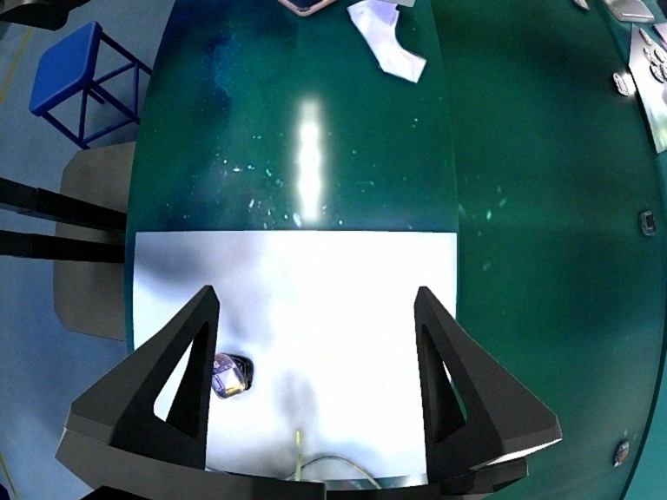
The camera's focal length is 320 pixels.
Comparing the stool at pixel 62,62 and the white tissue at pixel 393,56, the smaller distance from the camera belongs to the white tissue.
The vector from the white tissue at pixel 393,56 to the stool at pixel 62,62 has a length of 103.0 centimetres.
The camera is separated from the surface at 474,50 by 31.8 centimetres.
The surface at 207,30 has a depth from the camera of 31.5 centimetres.
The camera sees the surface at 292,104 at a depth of 30.7 centimetres.
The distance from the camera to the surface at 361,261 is 29.4 centimetres.
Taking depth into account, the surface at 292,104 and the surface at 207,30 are 17.3 centimetres apart.
